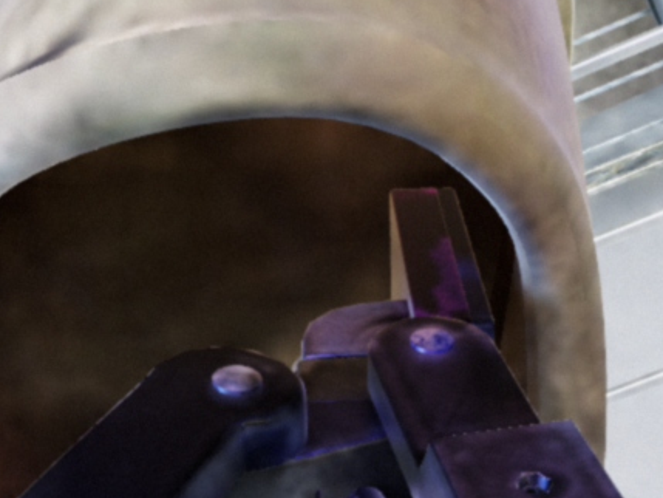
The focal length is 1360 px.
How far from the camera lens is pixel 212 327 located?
193 millimetres

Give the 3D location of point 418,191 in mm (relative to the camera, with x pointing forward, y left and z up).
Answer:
(167, -11, 7)

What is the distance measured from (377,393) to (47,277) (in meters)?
0.08

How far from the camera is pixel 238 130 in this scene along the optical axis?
0.18m

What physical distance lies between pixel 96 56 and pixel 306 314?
0.304 feet

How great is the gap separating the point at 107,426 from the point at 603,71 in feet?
2.43

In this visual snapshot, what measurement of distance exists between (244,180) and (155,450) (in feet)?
0.24

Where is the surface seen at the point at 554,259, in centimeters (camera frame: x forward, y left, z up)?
(13.3, -2.2, -0.1)

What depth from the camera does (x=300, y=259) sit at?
0.616 ft

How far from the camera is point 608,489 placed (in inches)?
3.88

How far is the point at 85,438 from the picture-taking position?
11.3cm

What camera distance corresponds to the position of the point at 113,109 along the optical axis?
0.340 feet

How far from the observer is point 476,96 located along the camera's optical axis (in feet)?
0.35

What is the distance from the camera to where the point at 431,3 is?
11.0cm

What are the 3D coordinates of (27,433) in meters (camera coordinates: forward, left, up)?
(0.201, 0.044, -0.027)

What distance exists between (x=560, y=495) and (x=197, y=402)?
0.04 meters

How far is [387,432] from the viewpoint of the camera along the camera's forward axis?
121 millimetres

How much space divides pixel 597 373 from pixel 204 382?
4.9cm
